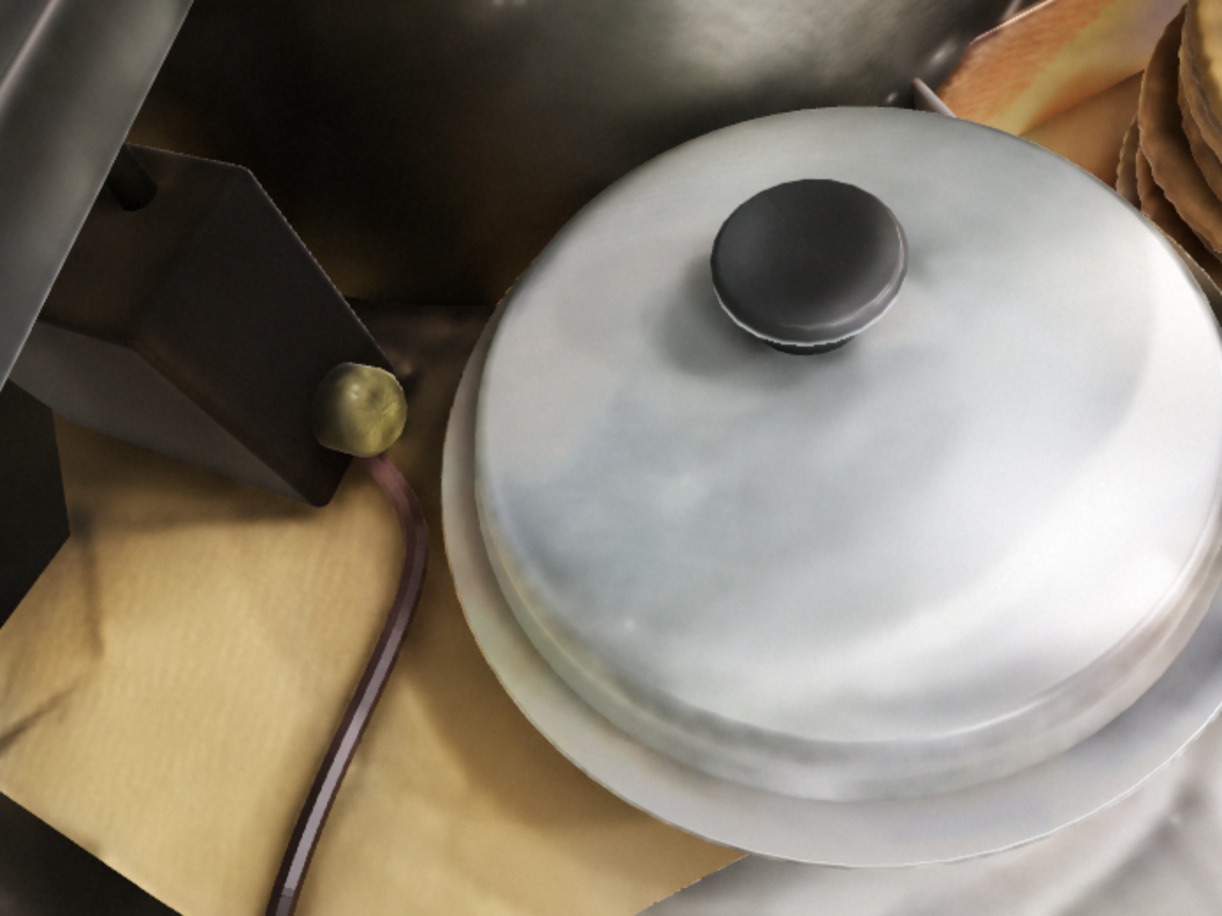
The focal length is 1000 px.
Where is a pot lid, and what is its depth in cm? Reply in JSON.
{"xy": [853, 480], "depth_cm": 18.1}
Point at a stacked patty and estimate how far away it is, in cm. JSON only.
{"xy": [1161, 145], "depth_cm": 23.3}
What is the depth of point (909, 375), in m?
0.19
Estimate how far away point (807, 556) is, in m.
0.18
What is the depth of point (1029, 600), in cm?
16.9
